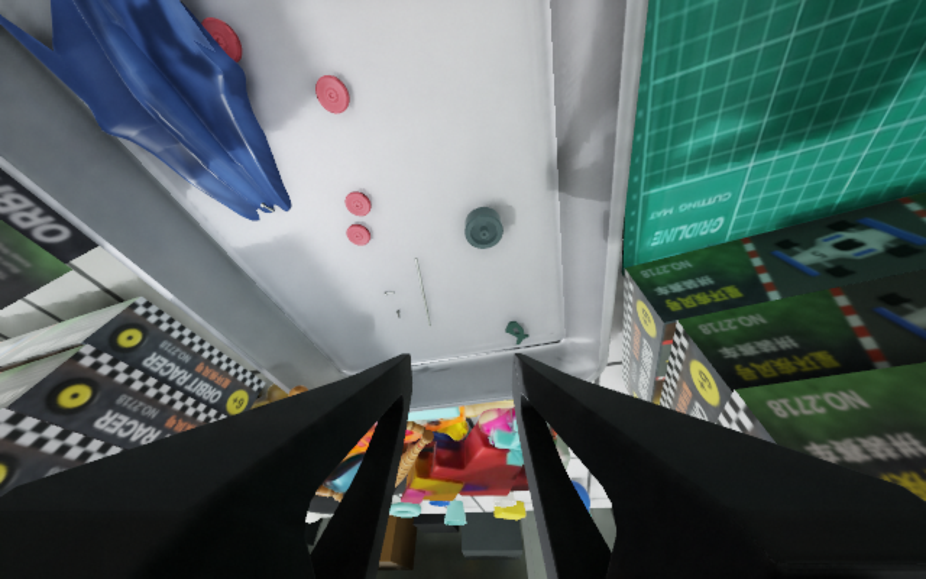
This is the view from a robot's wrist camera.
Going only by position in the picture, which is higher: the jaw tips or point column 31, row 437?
The jaw tips.
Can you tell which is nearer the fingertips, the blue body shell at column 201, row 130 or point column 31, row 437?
The blue body shell at column 201, row 130.
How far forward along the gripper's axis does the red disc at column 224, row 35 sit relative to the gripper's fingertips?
4.9 cm.
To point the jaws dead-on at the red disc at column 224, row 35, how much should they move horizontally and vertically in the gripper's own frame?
Left by 9.2 cm, up by 11.7 cm.
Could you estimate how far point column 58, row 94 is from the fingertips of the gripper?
20.5 cm.
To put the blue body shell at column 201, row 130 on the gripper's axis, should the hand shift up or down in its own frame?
Up.
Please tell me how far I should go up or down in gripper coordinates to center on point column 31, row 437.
Down by 6.1 cm.
